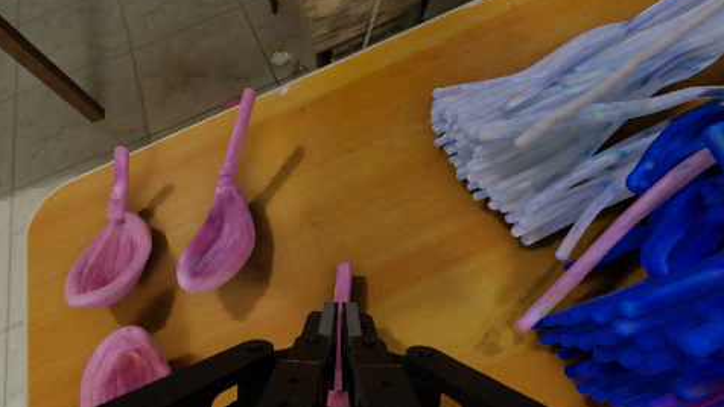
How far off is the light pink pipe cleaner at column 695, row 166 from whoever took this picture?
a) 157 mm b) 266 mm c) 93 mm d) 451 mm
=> a
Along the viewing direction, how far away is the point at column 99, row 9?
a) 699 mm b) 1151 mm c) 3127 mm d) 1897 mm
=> b
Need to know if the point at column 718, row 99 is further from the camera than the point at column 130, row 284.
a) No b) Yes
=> b
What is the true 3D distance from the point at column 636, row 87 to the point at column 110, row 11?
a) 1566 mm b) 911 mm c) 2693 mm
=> a
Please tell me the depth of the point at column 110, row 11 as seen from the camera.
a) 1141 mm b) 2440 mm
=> a
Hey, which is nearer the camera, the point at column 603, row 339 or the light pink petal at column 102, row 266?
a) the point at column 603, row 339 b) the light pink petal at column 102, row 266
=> a
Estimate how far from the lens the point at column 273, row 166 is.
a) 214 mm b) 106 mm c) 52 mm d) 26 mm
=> a
